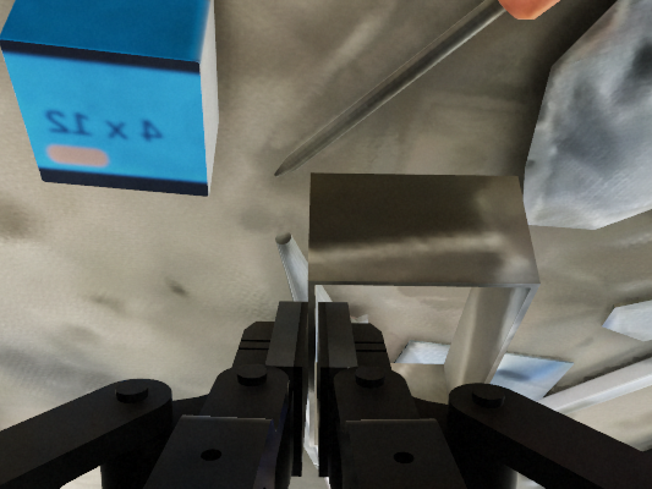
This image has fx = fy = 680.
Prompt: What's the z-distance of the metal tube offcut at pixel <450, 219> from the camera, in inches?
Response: Roughly 4.9 inches.

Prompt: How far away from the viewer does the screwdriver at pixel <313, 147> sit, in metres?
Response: It's about 0.211 metres away.

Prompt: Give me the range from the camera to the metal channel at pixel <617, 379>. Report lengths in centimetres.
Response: 36.9 centimetres.

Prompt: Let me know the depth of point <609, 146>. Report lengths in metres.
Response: Depth: 0.207 metres.

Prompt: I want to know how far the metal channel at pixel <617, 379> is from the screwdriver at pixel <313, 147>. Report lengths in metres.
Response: They're about 0.249 metres apart.

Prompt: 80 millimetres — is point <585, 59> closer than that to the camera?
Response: No

